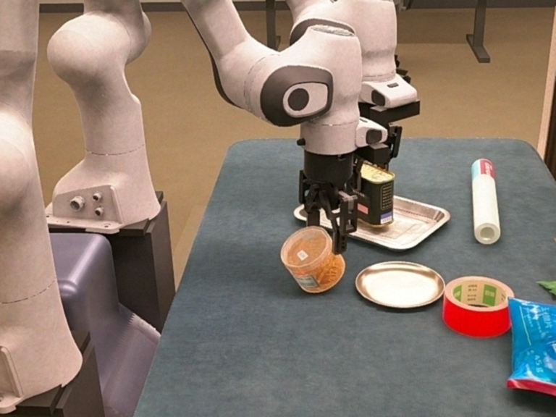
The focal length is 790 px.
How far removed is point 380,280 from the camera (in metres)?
1.296

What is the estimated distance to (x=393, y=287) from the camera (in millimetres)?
1274

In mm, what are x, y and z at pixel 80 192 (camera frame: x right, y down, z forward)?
(-366, -30, 1472)

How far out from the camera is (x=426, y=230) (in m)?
1.451

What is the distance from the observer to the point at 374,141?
1.195m

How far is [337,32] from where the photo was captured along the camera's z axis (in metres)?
1.099

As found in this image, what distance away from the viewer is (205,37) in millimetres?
1118

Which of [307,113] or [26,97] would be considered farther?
[307,113]

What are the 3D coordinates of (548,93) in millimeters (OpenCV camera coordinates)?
(712, -302, 2089)

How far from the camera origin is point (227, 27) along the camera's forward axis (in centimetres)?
112.1

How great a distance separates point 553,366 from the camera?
3.367 feet

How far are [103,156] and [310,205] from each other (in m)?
0.419

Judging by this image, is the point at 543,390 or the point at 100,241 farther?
the point at 100,241

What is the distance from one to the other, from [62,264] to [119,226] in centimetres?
17.7

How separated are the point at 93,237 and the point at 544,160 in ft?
4.316

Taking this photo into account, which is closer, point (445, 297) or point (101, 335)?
point (445, 297)

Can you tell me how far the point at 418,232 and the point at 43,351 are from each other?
0.711 metres

